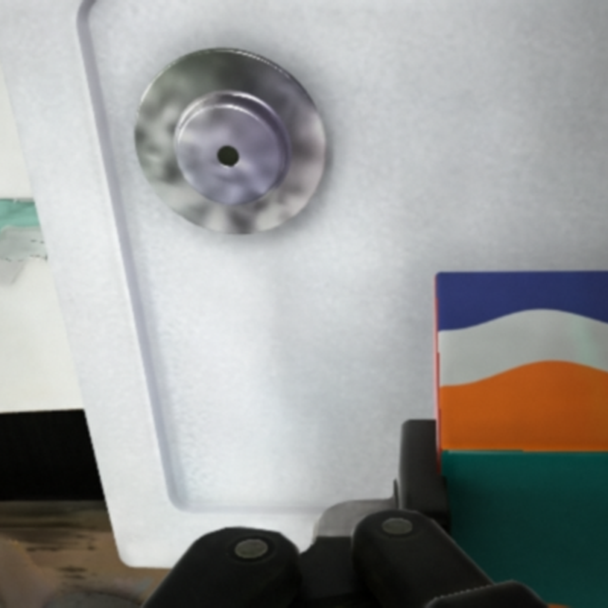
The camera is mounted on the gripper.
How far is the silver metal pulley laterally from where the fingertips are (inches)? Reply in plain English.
Compared with the fingertips, the silver metal pulley sits off to the side by 2.8 in to the left.
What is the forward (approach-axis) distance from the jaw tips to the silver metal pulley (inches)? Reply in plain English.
The remaining forward travel before the fingers are even with the silver metal pulley is 1.9 in.
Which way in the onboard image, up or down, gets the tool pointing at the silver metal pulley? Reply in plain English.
Judging by the wrist camera, the tool tip reaches alignment with the silver metal pulley by moving up.
